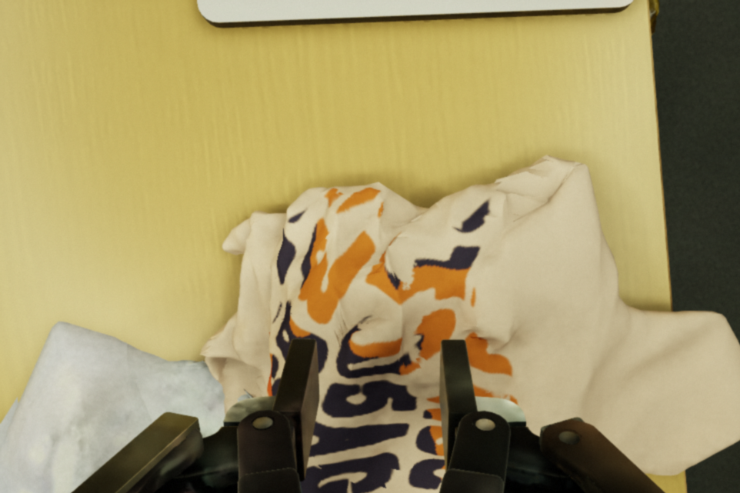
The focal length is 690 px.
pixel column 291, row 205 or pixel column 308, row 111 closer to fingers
pixel column 291, row 205

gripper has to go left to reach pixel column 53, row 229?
yes

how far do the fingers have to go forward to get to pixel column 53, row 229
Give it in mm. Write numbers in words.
one hundred twenty-eight millimetres

